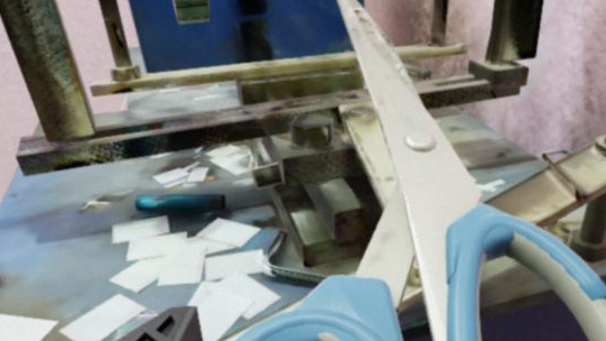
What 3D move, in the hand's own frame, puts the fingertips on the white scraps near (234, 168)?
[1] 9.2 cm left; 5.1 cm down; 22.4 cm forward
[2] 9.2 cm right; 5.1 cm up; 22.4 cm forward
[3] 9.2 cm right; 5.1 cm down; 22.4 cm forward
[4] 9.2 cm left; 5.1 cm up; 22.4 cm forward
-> [1] 9.2 cm left; 5.1 cm down; 22.4 cm forward
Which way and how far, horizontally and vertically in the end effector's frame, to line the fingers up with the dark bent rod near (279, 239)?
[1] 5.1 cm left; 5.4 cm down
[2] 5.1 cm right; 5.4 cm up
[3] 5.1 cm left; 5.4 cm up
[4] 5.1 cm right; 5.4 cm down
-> [1] 5.1 cm left; 5.4 cm down
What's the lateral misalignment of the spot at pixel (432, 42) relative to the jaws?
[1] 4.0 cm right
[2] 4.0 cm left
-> [1] 4.0 cm right
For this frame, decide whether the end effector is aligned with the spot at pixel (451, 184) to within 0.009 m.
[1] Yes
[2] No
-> [2] No
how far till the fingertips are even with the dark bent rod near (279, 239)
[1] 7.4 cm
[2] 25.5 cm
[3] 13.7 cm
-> [3] 13.7 cm
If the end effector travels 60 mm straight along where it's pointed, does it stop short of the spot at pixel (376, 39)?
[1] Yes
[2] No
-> [1] Yes
